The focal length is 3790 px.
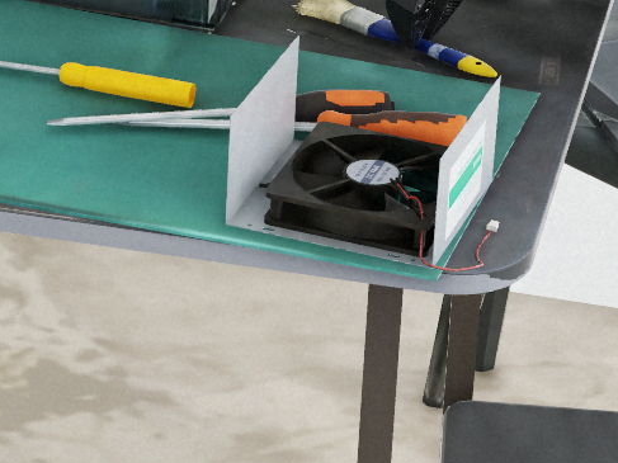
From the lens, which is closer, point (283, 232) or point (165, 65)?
point (283, 232)

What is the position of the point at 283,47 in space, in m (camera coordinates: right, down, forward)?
(-0.019, -0.140, 2.886)

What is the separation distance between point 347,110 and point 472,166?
0.150 meters

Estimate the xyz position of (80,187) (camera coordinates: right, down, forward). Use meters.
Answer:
(-0.161, -0.031, 2.674)

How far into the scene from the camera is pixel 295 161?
2673mm

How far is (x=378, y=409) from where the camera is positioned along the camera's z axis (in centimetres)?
276.0

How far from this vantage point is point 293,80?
2.719 metres

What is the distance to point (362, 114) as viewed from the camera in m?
2.744

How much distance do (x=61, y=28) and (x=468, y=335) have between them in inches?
22.51

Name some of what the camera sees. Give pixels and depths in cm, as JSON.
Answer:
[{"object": "blue handled brush", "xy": [366, 27], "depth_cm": 290.8}, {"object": "grey metal cover", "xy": [339, 173], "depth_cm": 267.2}, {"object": "yellow handled screwdriver", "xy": [136, 84], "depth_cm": 278.8}]

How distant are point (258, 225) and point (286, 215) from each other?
0.071 feet

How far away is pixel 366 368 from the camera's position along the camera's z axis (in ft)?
9.004

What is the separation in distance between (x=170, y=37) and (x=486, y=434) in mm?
526

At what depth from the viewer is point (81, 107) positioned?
278.2cm

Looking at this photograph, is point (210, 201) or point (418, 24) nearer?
point (210, 201)

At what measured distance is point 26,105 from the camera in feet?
9.120

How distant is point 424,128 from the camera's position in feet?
8.952

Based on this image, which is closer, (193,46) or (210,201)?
(210,201)
